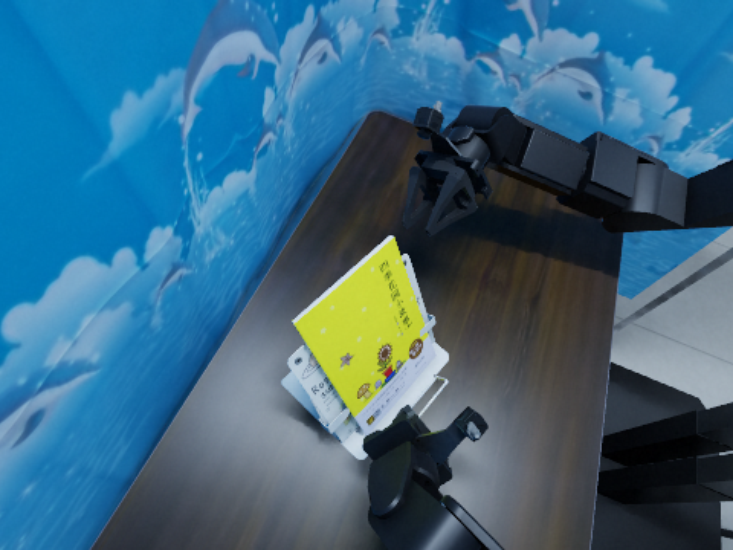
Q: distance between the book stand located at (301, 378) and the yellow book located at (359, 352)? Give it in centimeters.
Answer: 7.9 centimeters
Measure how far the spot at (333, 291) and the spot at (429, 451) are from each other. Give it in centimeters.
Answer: 21.8 centimeters
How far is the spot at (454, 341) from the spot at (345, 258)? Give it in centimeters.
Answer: 23.3 centimeters
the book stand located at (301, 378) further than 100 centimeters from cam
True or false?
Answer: false
